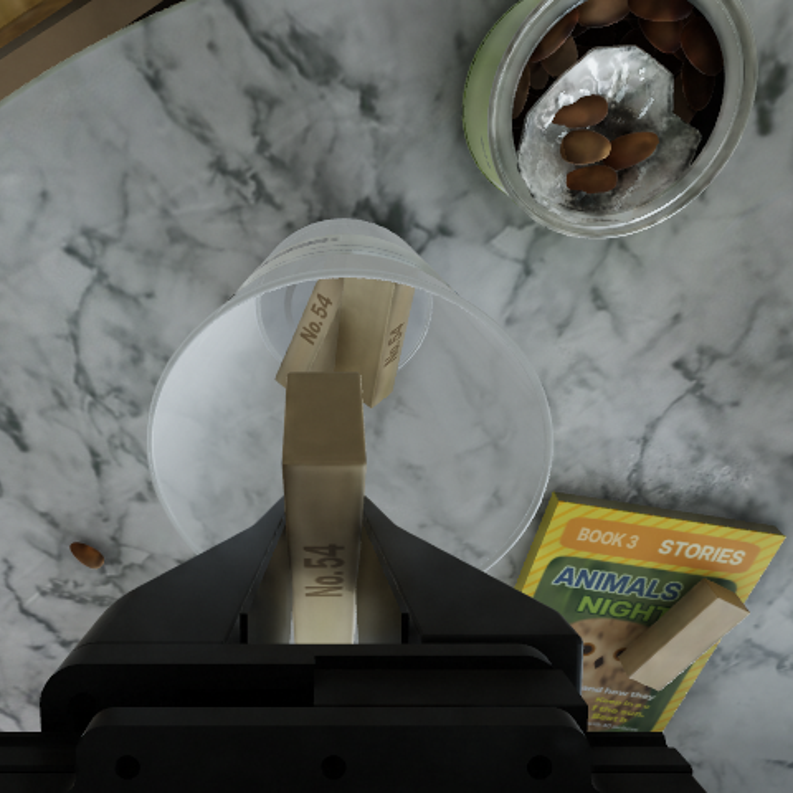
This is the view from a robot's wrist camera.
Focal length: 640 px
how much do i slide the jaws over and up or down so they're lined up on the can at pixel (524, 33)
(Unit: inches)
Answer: right 3 inches and up 6 inches
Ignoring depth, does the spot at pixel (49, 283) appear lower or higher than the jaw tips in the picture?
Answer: higher
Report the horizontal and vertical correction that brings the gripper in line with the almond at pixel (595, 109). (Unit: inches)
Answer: right 4 inches and up 5 inches
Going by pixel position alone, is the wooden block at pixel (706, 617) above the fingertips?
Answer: no
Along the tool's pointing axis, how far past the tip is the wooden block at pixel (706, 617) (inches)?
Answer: approx. 8 inches
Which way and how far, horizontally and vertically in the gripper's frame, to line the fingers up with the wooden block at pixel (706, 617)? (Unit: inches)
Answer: right 8 inches and down 4 inches
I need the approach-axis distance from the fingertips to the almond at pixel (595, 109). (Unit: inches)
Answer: approx. 3 inches
